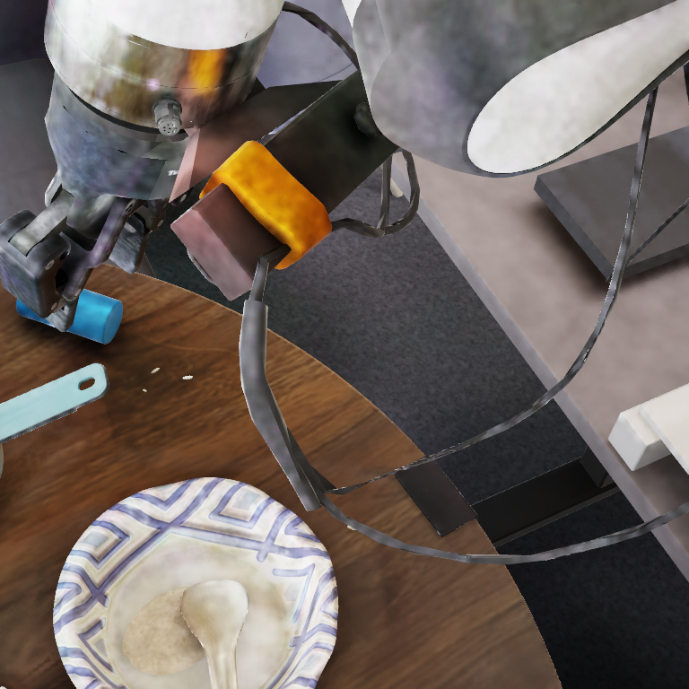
<question>whats closer to the camera the cream spoon located at (x=208, y=606) or pixel (x=31, y=192)</question>
<answer>cream spoon located at (x=208, y=606)</answer>
<question>Which is farther out, pixel (x=55, y=91) or pixel (x=476, y=673)?</question>
<answer>pixel (x=476, y=673)</answer>
<question>I want to know how far the small measuring cup located at (x=24, y=413) is from the camera. (Unit: centimetres)</question>
<answer>64.2</answer>
